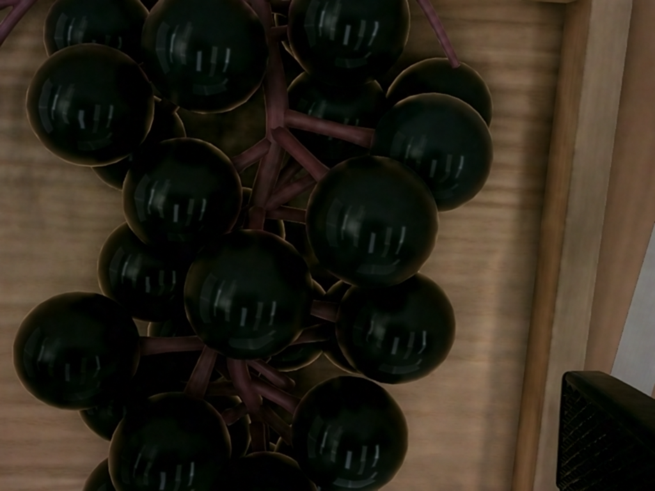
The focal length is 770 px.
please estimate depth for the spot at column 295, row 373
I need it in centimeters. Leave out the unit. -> 18
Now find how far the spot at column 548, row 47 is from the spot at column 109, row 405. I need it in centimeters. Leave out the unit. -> 11
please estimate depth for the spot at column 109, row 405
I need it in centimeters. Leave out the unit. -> 14
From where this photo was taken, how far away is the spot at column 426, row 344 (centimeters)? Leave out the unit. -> 13
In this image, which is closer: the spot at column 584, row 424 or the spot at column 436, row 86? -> spot at column 584, row 424
